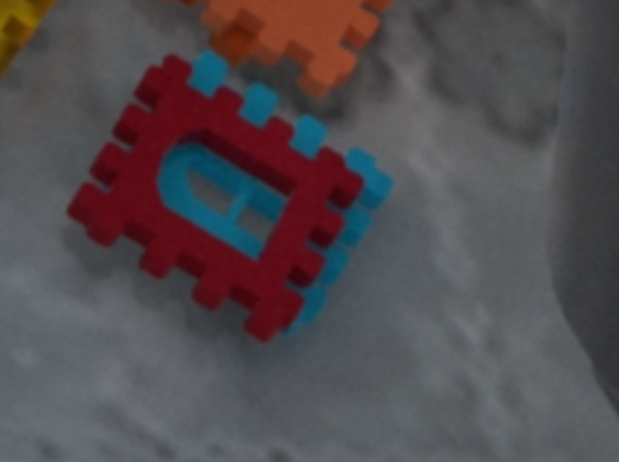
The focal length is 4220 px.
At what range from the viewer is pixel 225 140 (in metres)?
0.793

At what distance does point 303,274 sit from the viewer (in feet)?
2.570

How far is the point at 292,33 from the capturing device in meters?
0.815

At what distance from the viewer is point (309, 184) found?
2.609ft

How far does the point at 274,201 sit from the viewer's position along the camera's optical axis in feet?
2.612

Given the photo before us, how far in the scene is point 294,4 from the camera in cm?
81.9

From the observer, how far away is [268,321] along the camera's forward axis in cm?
77.2

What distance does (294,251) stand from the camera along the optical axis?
78.4cm

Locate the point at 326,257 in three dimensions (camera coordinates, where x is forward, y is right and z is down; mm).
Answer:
(794, 3, 5)

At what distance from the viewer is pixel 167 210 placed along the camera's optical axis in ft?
2.550
